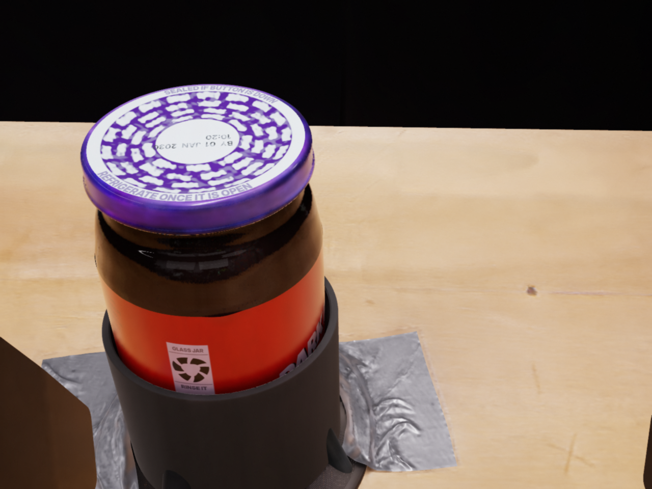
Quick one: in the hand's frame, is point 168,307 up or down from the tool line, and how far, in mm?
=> Down by 22 millimetres.
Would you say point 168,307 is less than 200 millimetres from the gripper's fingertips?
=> Yes.
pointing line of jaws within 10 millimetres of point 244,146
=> No.
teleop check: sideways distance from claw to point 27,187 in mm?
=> Left by 176 millimetres.
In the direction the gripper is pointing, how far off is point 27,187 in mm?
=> 334 millimetres.
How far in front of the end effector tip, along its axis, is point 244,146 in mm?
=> 124 millimetres.
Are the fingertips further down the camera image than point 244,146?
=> Yes.
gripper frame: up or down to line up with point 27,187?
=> Down.
